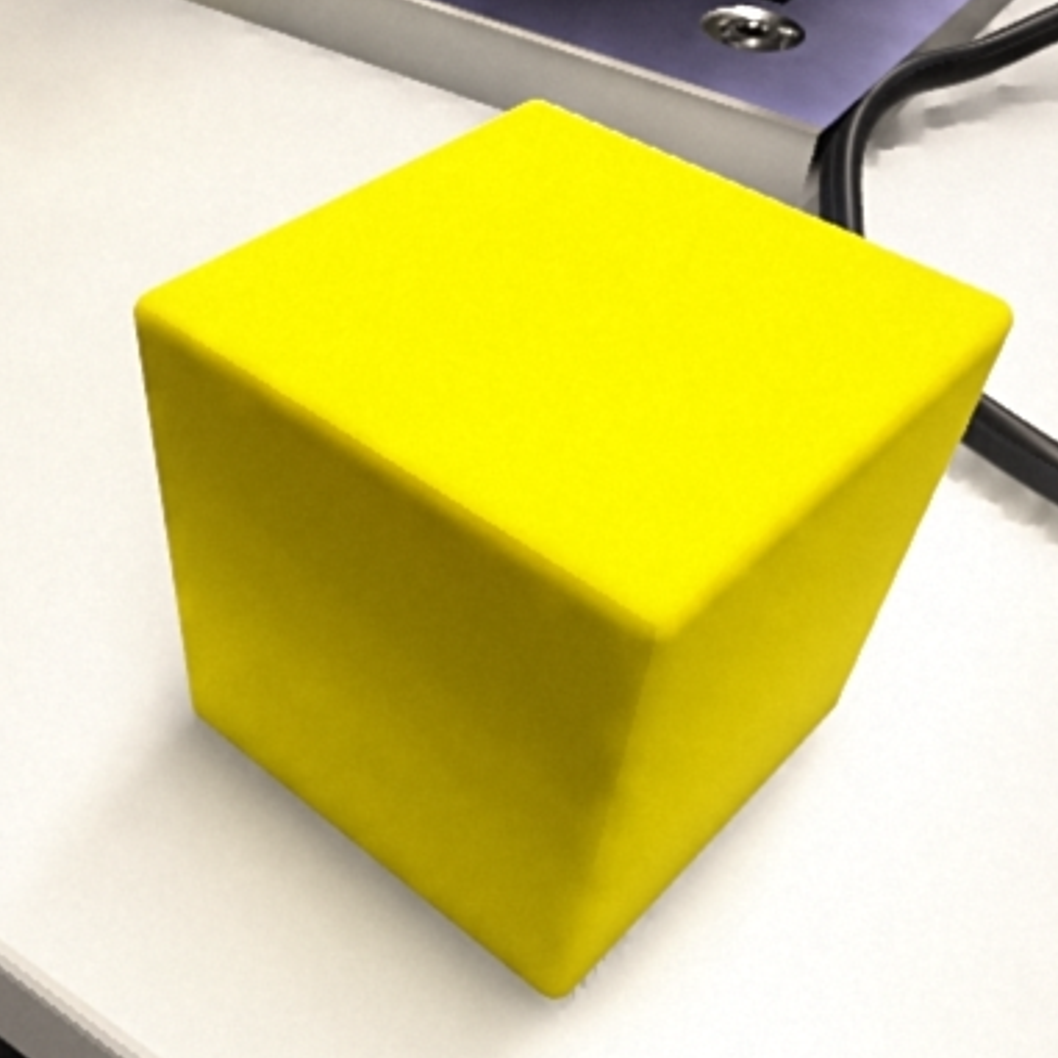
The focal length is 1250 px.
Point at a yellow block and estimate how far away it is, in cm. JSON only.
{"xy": [626, 537], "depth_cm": 8.0}
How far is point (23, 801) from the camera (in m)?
0.127
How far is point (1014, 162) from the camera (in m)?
0.222
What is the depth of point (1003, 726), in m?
0.137
